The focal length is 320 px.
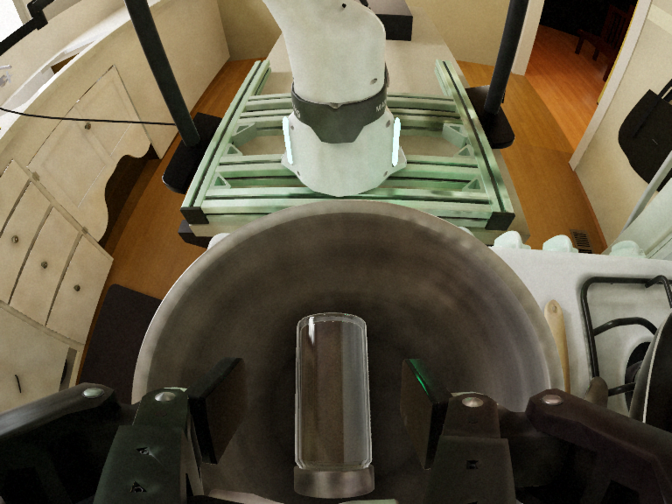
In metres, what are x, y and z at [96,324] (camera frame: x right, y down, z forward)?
(-1.161, 0.350, 1.212)

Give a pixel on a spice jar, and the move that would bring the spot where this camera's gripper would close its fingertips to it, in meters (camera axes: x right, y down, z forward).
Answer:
(325, 352), offset (-0.001, 0.003, 0.048)

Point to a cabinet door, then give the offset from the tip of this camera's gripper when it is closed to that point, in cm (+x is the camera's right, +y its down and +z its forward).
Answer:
[67,163], offset (-118.1, -44.0, 90.7)

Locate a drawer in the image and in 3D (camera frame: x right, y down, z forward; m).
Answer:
(73, 290), at (-1.190, 0.177, 1.094)

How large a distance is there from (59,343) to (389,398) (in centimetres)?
149.8

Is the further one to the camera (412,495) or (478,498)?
(412,495)

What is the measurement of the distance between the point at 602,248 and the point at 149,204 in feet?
8.35

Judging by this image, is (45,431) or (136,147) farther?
(136,147)

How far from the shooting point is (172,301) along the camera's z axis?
12.6cm

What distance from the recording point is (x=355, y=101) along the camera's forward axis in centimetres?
32.3

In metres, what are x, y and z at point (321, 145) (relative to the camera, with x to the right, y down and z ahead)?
(-0.018, -0.131, 0.377)

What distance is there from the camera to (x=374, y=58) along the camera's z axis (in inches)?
11.36

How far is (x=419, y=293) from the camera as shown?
176mm

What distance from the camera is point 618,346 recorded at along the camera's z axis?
22.4cm

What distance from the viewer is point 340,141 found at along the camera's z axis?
363mm

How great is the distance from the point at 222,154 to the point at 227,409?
0.50 m

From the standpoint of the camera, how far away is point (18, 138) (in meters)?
0.72

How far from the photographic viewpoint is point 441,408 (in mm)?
69

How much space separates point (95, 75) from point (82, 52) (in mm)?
145

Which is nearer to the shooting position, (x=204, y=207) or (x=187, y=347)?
(x=187, y=347)
